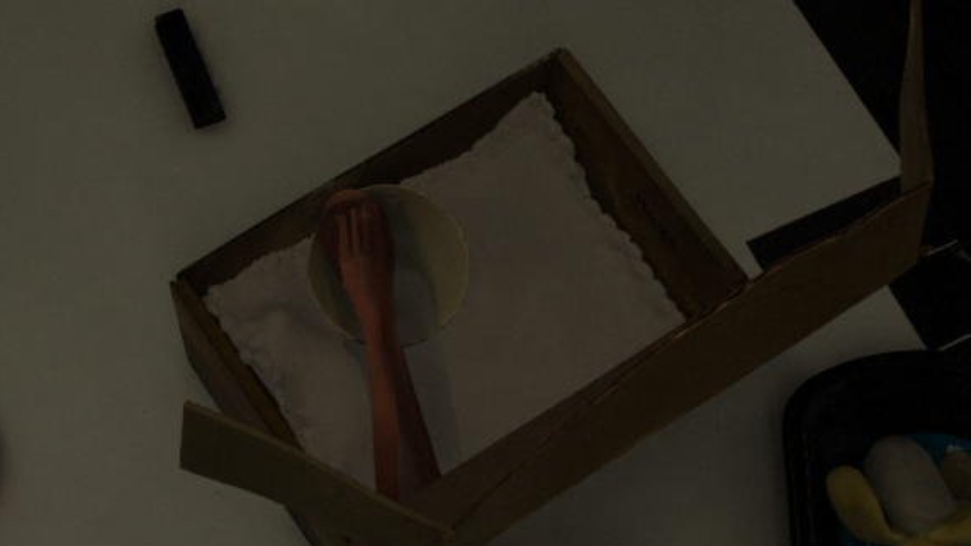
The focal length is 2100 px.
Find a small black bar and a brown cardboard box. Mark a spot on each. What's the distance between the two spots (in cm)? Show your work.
Small black bar: pixel (197, 95), depth ≈ 116.5 cm
Brown cardboard box: pixel (432, 529), depth ≈ 75.9 cm
Offset in the image plane ≈ 24.1 cm
Depth offset = 116.5 - 75.9 = 40.6 cm
Total distance = √(offset in the image plane² + depth offset²) = √(24.1² + 40.6²) = 47.2 cm
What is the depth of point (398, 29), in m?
1.206
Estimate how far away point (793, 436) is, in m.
1.080
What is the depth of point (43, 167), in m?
1.163
